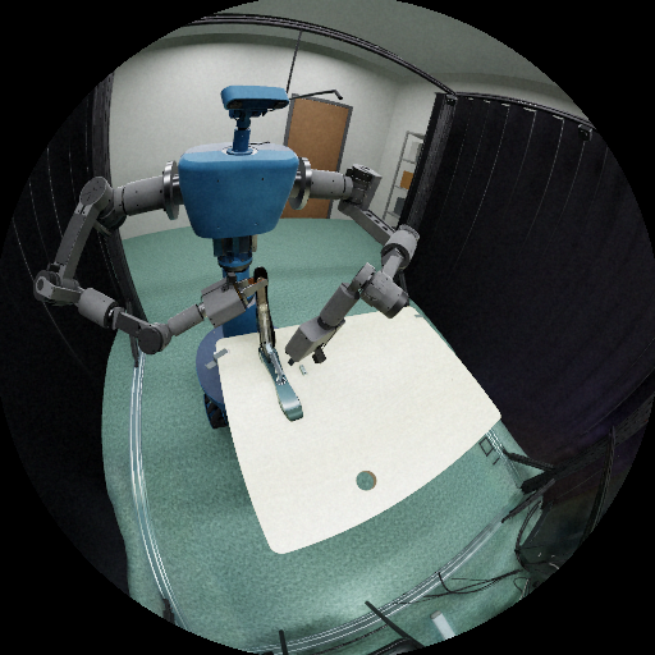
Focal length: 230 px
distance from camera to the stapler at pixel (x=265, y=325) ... 23.5 inches
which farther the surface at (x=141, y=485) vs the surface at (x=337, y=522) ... the surface at (x=141, y=485)
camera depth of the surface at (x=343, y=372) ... 25.7 inches
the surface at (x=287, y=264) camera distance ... 93.0 inches
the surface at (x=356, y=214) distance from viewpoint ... 27.1 inches
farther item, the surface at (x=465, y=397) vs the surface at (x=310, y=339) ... the surface at (x=465, y=397)
